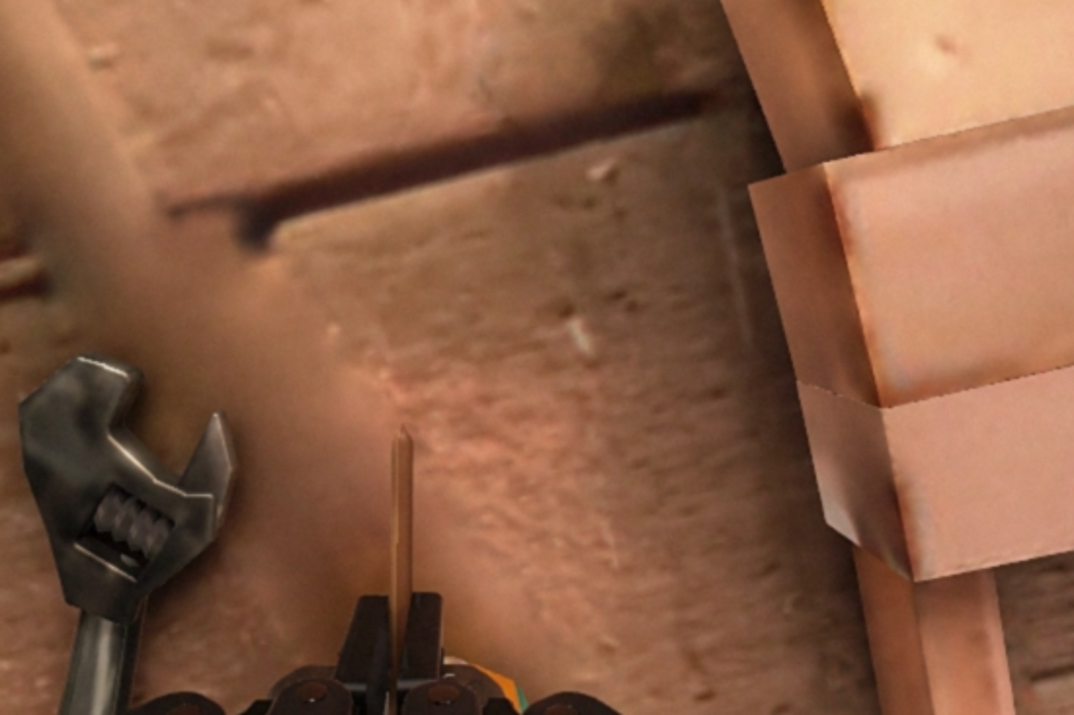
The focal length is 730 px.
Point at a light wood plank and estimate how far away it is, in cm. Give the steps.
Position in the image: (977, 258)
Opposite edges: (916, 142), (973, 388)
Size in pixels = √((973 - 916)² + (388 - 142)²) = 253 px
Physical size ≈ 4.7 cm
Depth = focal length · physical size / size in pixels = 730 · 4.7 / 253 = 13.6 cm
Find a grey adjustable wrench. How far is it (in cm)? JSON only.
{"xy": [102, 512], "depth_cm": 19.3}
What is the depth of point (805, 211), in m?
0.142
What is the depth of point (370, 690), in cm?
12.8
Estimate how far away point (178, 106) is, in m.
0.190
